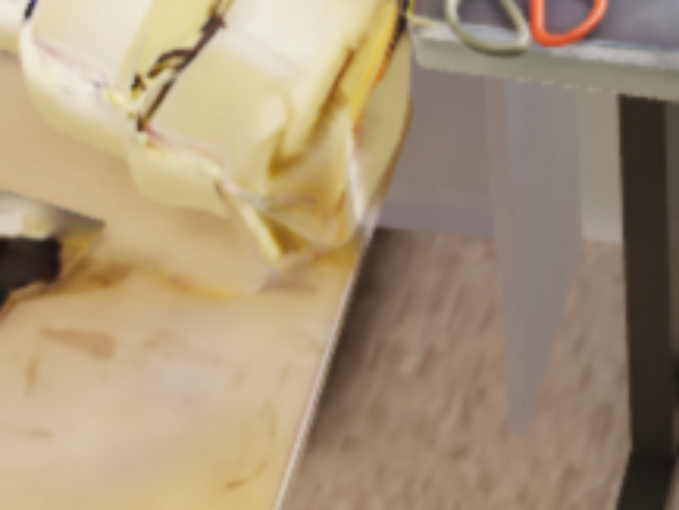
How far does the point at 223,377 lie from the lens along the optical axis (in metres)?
2.732

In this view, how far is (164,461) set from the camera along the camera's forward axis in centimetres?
267.4

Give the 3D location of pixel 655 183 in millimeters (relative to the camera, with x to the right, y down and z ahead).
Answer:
(267, -61, 3061)

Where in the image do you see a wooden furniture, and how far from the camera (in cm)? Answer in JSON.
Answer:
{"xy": [167, 505], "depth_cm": 264.2}

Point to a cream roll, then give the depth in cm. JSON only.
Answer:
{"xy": [154, 45], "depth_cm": 274.7}

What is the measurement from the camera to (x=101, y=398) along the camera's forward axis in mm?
2728

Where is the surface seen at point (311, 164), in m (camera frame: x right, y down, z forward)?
(-0.021, -0.069, 2.750)

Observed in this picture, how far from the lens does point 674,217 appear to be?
10.246 ft

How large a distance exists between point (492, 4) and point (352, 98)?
0.151m

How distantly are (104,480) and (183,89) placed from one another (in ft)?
1.002

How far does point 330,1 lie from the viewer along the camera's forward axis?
9.167 ft

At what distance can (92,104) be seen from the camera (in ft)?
9.083

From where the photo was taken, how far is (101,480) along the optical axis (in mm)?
2666

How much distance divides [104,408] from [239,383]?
0.336 feet

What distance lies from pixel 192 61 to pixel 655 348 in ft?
2.109

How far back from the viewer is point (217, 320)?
2.778 metres
